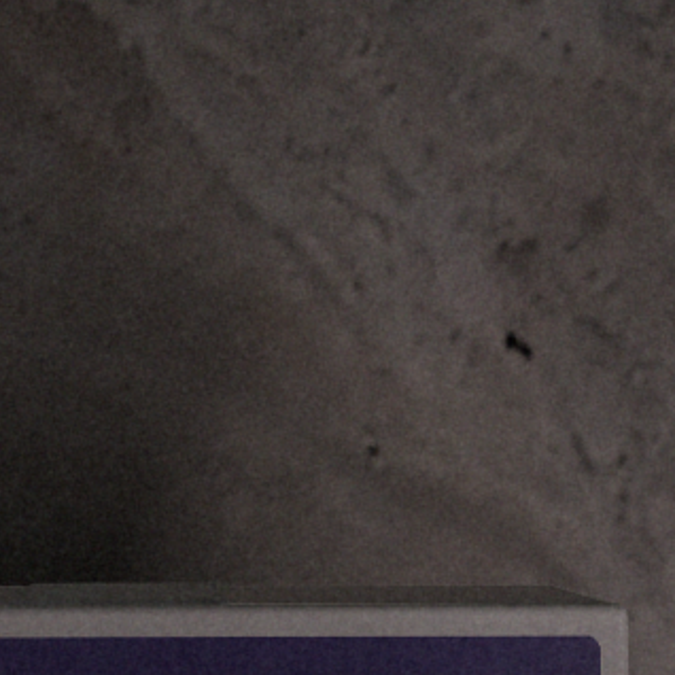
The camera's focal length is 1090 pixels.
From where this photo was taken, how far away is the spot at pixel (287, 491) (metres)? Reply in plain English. The estimated depth of the spot at pixel (287, 491) from the camera is 0.162 metres.
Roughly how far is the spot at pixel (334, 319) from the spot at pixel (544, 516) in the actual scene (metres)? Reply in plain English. As the crow flies, the spot at pixel (334, 319) to the spot at pixel (544, 516) is 0.043 metres.
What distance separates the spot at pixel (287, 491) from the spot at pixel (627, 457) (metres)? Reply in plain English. The estimated distance from the spot at pixel (627, 457) to the spot at pixel (287, 491) is 0.051 metres.
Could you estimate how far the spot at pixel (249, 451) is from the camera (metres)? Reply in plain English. In this image, the depth of the spot at pixel (249, 451) is roughly 0.163 metres.
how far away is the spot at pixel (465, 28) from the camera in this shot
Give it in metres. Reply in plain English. The distance from the camera to the spot at pixel (465, 28) is 0.174 metres.
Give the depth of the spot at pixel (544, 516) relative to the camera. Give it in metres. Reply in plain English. The depth at the spot at pixel (544, 516) is 0.165 metres.
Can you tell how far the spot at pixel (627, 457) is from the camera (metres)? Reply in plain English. The depth of the spot at pixel (627, 457) is 0.167 metres.
